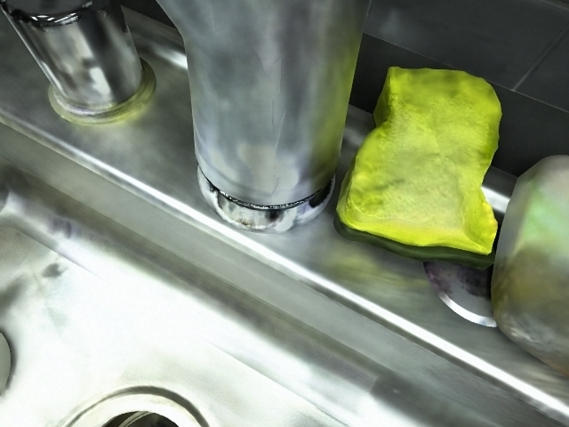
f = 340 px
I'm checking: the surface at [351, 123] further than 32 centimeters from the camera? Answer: no
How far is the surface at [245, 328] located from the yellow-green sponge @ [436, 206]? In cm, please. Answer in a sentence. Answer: It comes to 16.3 centimeters.
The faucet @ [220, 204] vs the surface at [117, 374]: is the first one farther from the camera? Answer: no
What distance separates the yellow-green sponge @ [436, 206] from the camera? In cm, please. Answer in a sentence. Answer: It's 12.9 centimeters away.
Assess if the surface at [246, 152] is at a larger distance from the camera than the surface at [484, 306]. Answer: no
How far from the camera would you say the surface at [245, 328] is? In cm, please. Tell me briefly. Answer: Depth: 24.1 centimeters.
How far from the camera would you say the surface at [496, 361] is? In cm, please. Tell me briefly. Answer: Roughly 13.0 centimeters.
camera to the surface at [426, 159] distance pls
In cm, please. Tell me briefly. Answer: Estimated at 14.1 centimeters.
